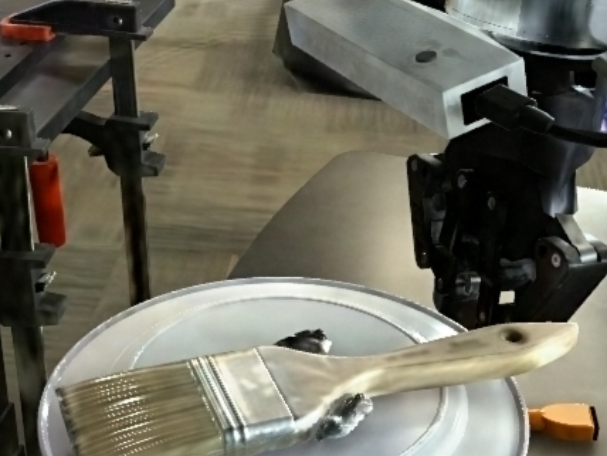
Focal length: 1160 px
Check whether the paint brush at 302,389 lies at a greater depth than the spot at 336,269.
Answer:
No.
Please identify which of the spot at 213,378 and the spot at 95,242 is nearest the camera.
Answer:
The nearer one is the spot at 213,378.
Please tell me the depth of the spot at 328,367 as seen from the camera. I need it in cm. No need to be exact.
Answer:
The camera is 44 cm from the spot at 328,367.
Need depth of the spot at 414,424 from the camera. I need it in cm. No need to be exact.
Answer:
It's 43 cm away.
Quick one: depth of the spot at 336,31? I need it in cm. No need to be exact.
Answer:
Depth: 48 cm.
